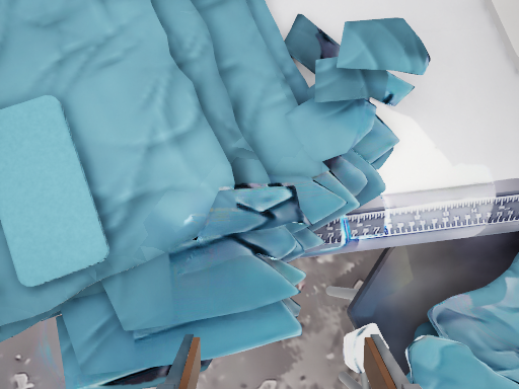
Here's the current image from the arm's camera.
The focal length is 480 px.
To line the gripper up with the teal rounded rectangle in its own frame, it must move 5.6 cm up.
The alignment correction needed for pixel [33, 209] in the gripper's frame is 15.5 cm left and 4.4 cm up.
In my own camera frame, to point at pixel [137, 61] I have to go up.
To aim the arm at pixel [95, 85], jog it 12.4 cm left and 12.4 cm up.
The camera is separated from the teal rounded rectangle by 31.0 cm.
Moving straight along its axis, the tool tip reaches the level of pixel [33, 209] after 10.1 cm.
Counting only the direction the gripper points, pixel [137, 61] is ahead of the jaw tips by 14.9 cm.
